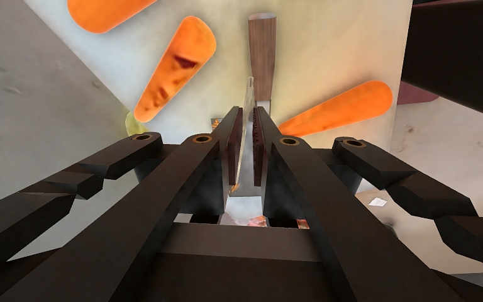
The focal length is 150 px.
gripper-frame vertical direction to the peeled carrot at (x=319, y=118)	Down
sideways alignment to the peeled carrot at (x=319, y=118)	Right by 0.094 metres
